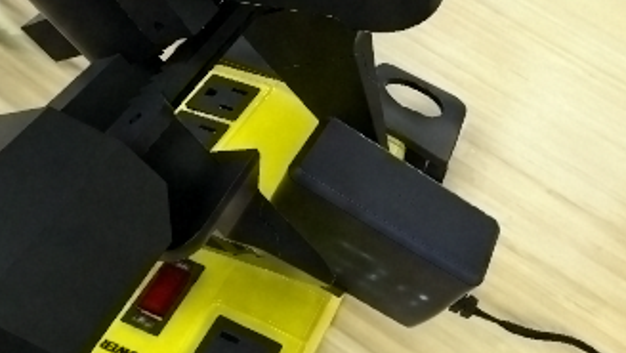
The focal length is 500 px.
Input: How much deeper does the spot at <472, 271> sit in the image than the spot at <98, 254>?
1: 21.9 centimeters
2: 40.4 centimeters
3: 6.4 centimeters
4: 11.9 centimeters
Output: 3
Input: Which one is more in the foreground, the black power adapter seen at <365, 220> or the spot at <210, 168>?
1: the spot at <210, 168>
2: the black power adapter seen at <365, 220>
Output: 1
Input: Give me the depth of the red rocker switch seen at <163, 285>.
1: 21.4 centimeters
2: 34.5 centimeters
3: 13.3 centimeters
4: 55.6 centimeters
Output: 1
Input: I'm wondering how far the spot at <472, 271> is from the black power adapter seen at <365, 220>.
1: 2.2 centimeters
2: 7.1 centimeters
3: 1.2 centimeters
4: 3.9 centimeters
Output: 4
